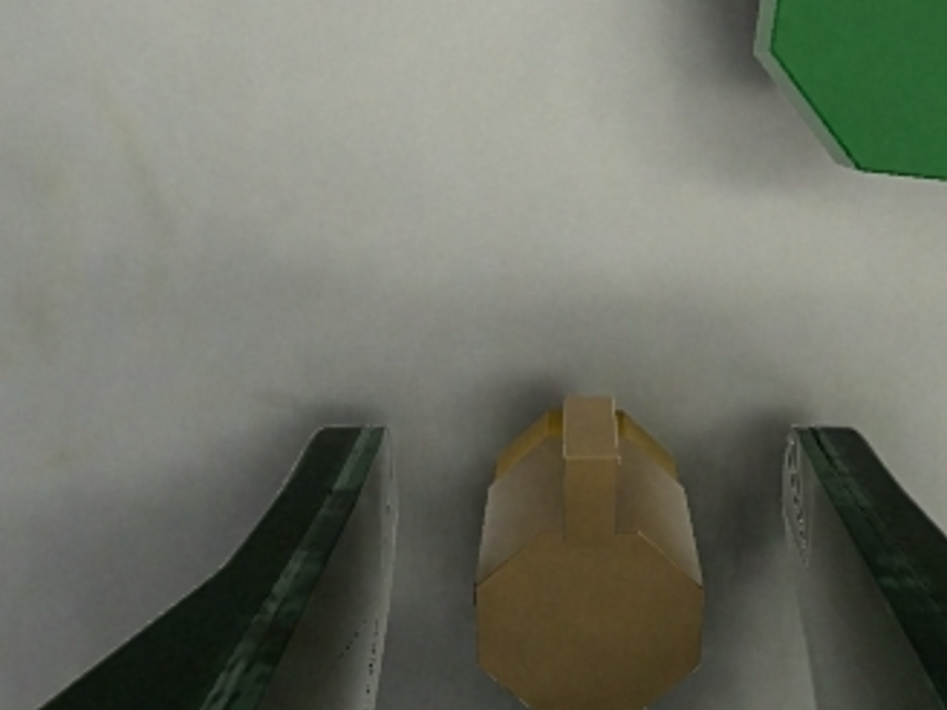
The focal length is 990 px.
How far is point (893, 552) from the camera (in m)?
0.085
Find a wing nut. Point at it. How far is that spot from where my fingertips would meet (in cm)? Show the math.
Where the fingertips would meet: at (576, 541), depth: about 11.3 cm
Wing nut: at (616, 601), depth: about 9.5 cm
Ahead = object depth - fingertip depth = 9.5 - 11.3 = -1.8 cm
Right of the fingertips: about 0.4 cm
Down from the fingertips: about 0.1 cm
Straight-line distance = sqrt(ahead^2 + right^2 + down^2) = sqrt((-1.8)^2 + 0.4^2 + 0.1^2) = 1.8 cm
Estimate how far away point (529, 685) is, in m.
0.098
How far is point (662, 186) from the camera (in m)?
0.109
